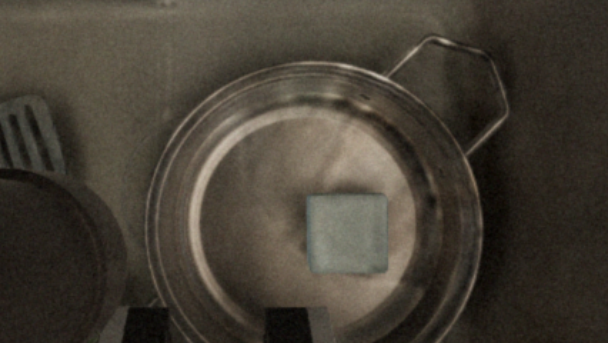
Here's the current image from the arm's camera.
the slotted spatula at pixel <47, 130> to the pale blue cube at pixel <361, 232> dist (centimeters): 11
